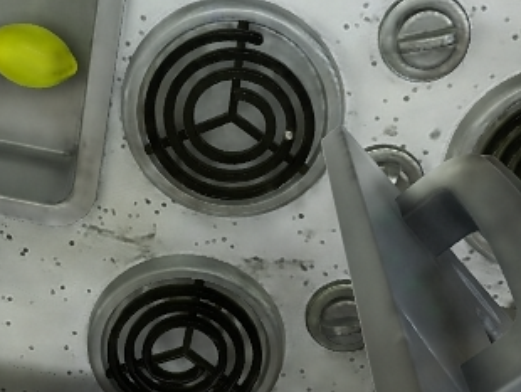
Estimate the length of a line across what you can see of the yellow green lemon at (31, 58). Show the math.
True span: about 3.8 cm
Opposite edges: (31, 25), (31, 87)
Span in the image = 87 - 25 = 62 px
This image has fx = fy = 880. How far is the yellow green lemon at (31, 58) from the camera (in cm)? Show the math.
Distance from the camera = focal length * true span / span in the image = 880 * 3.8 / 62 = 53.9 cm
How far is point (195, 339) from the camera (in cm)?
59.8
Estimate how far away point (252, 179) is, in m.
0.537
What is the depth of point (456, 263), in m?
0.299
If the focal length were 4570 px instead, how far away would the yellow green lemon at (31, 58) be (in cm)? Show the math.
Distance from the camera = focal length * true span / span in the image = 4570 * 3.8 / 62 = 280.1 cm
